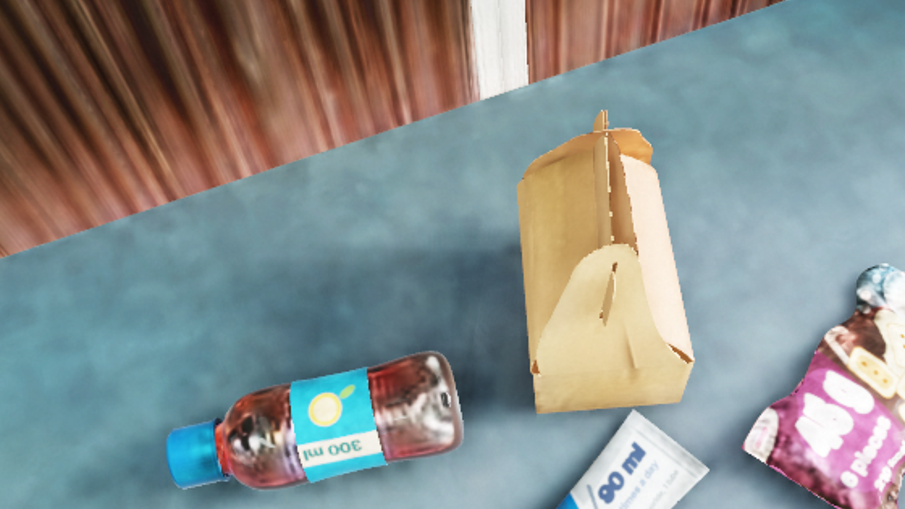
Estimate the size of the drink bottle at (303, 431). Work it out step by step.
True size ~ 13.2 cm
Opposite edges: (216, 450), (457, 398)
Size in pixels = sqrt((457 - 216)**2 + (450 - 398)**2) = 247 px
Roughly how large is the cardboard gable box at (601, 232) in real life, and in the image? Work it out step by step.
True size ~ 15.8 cm
Opposite edges: (593, 123), (615, 407)
Size in pixels = sqrt((615 - 593)**2 + (407 - 123)**2) = 285 px
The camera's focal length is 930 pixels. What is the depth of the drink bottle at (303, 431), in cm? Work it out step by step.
Depth = focal length * true size / size in pixels = 930 * 13.2 / 247 = 49.7 cm
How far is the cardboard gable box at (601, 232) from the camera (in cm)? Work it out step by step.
Depth = focal length * true size / size in pixels = 930 * 15.8 / 285 = 51.6 cm
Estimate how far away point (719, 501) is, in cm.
49.5
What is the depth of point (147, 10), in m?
0.766
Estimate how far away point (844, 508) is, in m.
0.476
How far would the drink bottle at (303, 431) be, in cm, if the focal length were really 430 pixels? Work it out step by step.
Depth = focal length * true size / size in pixels = 430 * 13.2 / 247 = 23.0 cm
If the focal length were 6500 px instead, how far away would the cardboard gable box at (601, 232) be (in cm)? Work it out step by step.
Depth = focal length * true size / size in pixels = 6500 * 15.8 / 285 = 360.4 cm
